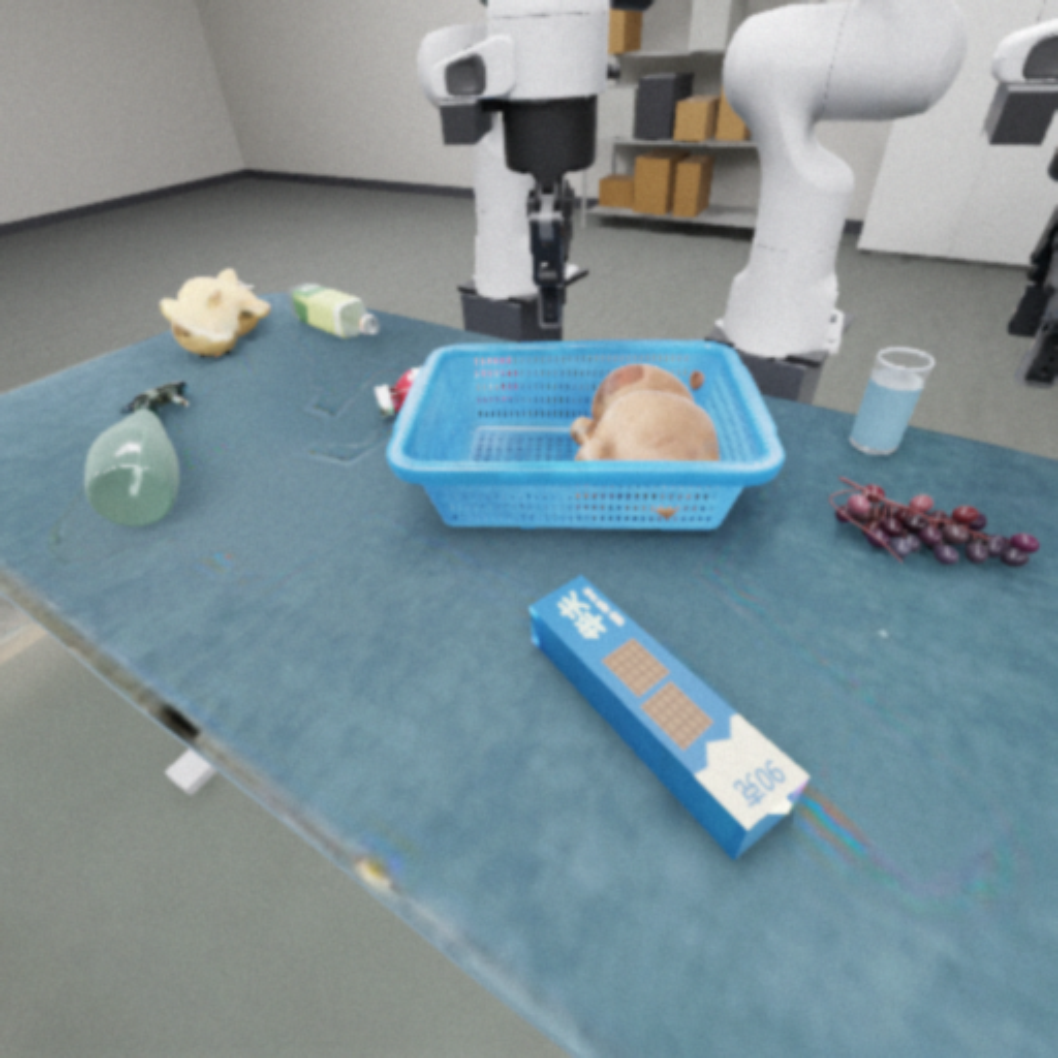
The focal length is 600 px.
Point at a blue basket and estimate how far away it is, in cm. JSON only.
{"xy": [749, 449], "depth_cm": 54.7}
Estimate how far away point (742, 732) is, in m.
0.377
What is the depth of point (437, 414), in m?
0.637
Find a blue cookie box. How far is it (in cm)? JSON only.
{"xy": [649, 711], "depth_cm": 39.1}
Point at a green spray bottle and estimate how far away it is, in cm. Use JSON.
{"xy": [125, 449], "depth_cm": 60.0}
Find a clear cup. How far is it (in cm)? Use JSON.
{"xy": [887, 410], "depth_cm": 63.9}
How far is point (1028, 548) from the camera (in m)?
0.519
